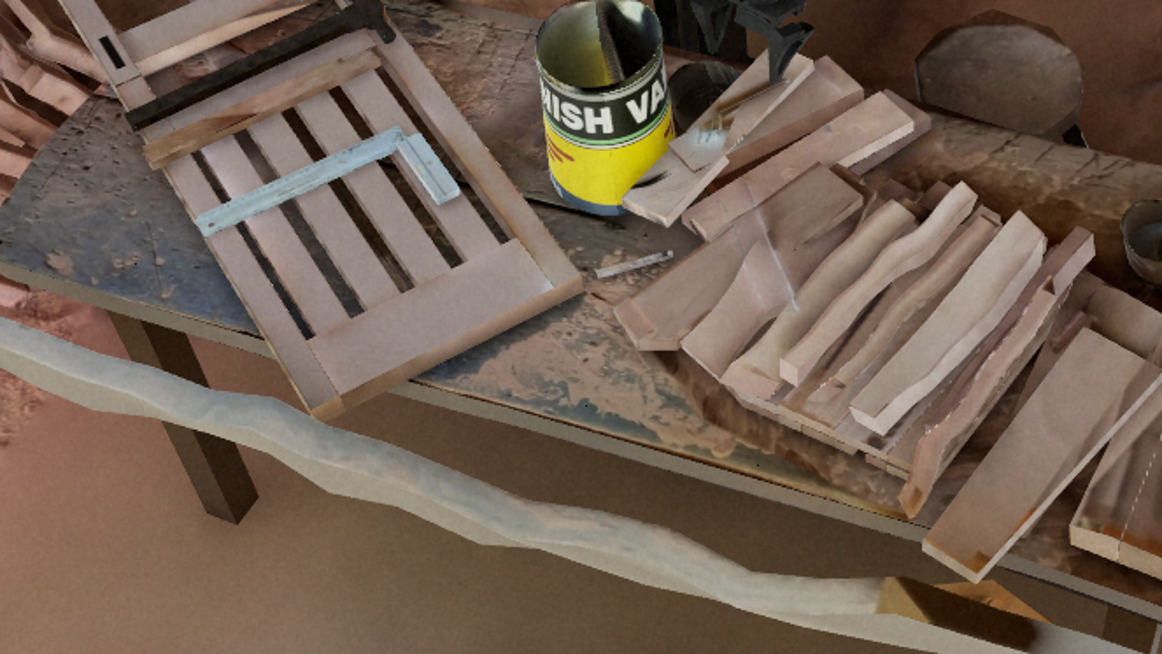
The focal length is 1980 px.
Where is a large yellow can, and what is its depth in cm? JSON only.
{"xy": [586, 76], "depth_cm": 245.2}
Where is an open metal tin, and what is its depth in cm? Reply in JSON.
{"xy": [1154, 249], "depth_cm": 231.0}
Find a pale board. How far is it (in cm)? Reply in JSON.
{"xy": [666, 183], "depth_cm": 234.9}
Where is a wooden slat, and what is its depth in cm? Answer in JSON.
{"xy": [1033, 321], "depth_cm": 218.0}
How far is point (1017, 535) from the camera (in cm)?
204.9
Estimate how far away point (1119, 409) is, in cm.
210.8
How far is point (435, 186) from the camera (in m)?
2.395
